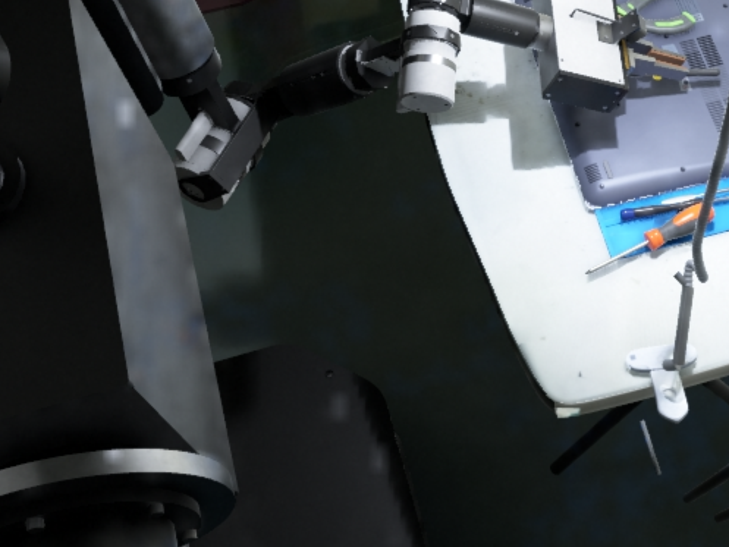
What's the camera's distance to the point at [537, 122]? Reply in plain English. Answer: Roughly 1236 mm.
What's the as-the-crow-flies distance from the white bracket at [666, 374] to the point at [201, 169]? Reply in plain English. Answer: My estimate is 577 mm.
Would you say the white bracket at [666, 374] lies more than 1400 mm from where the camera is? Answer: Nope
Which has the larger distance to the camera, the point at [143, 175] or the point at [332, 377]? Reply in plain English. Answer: Farther: the point at [332, 377]
